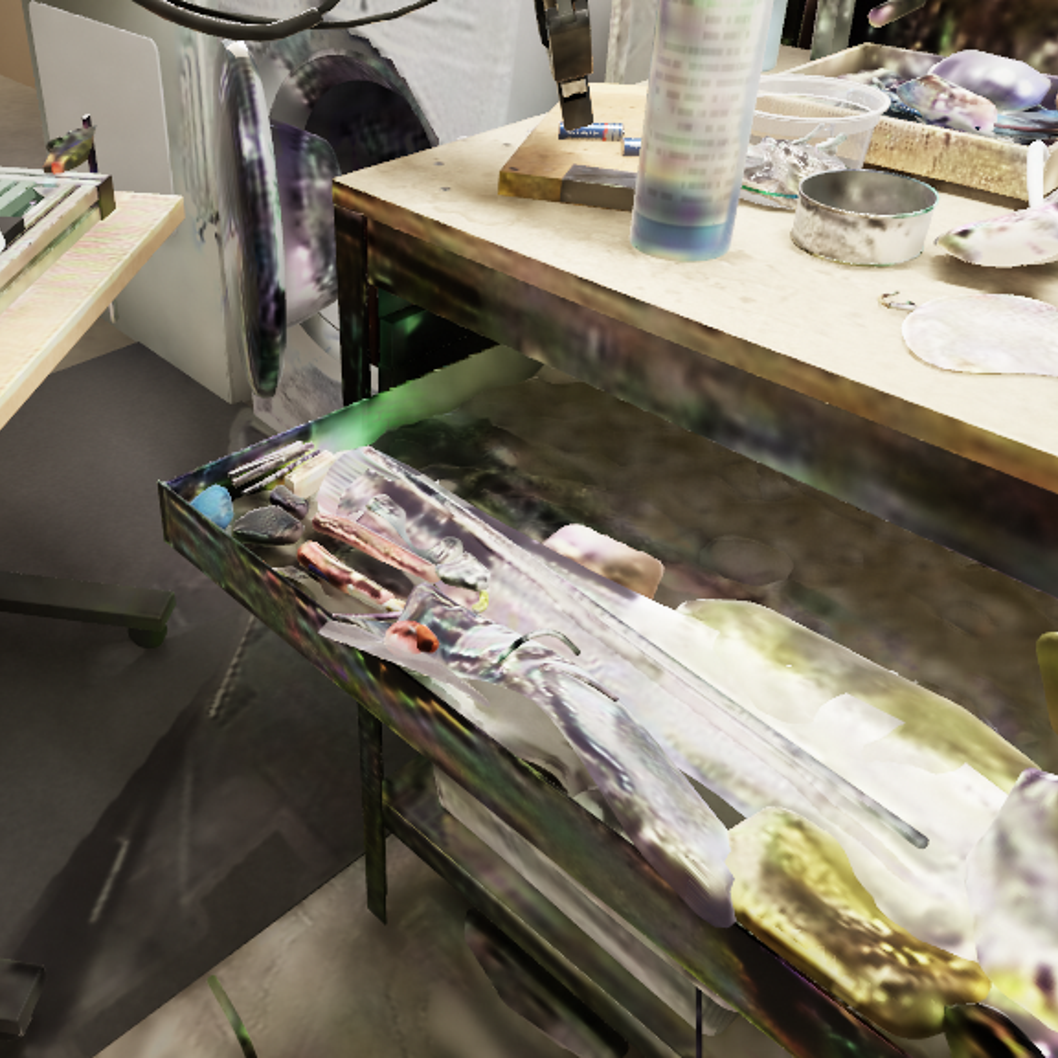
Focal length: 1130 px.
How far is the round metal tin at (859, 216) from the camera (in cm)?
69.1
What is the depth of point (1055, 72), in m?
1.012
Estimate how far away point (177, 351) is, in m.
2.517
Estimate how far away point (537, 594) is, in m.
0.688
